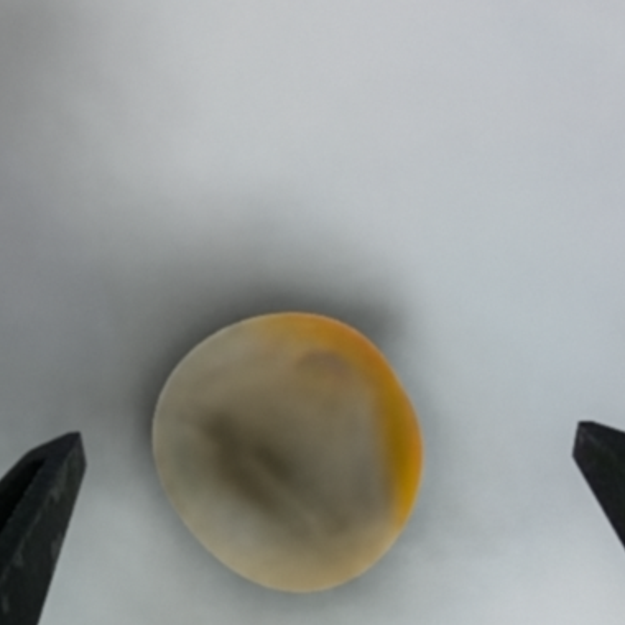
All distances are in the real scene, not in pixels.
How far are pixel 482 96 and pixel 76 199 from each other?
0.122 m

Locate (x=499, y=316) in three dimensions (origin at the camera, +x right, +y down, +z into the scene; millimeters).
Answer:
(52, 2, 184)

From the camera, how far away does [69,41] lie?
18.6 cm

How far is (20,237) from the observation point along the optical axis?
0.584ft

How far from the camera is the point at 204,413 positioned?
14.5cm

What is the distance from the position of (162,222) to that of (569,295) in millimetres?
118

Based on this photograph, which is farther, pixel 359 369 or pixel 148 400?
pixel 148 400

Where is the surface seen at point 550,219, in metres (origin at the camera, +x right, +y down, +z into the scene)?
(0.067, -0.026, 0.188)

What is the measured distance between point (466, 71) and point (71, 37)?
0.382 feet

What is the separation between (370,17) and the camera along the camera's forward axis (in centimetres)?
19.2

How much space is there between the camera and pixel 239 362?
0.470 feet

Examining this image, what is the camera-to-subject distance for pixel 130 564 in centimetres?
16.9

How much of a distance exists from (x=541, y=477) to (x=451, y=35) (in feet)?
0.424

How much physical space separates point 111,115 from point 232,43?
0.137ft

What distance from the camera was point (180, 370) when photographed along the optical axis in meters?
0.151

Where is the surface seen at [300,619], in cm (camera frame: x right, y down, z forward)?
(-0.4, 8.5, 17.0)

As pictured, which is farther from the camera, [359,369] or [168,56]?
[168,56]

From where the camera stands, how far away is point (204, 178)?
0.602 feet

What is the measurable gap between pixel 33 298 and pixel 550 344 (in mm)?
147

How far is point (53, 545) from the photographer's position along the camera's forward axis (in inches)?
3.84
